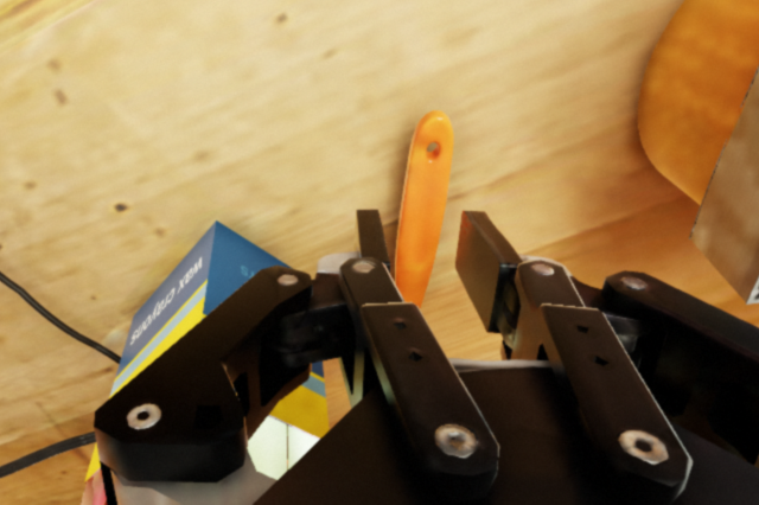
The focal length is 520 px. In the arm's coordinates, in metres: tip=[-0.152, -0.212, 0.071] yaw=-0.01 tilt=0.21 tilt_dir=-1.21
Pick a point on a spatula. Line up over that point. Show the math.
Spatula: pixel (414, 255)
Going straight down, the gripper lands at: (388, 160)
Error right in the picture: about 0.012 m
Error up in the picture: about -0.038 m
Picture right, in the arm's axes = (cos(yaw), sin(yaw)) = (cos(-0.01), sin(-0.01)) = (1.000, -0.010)
Picture up, in the arm's axes = (-sin(yaw), cos(yaw)) = (0.010, 1.000)
Move = error right * picture right + error up * picture up = 0.012 * (1.000, -0.010) + (-0.038) * (0.010, 1.000) = (0.012, -0.038) m
Target = tip + move = (-0.152, -0.212) + (0.012, -0.038) = (-0.140, -0.250) m
Distance to move = sqrt(0.012^2 + (-0.038)^2) = 0.040 m
Already lined up (within 0.02 m)? 0.040 >= 0.02, so no
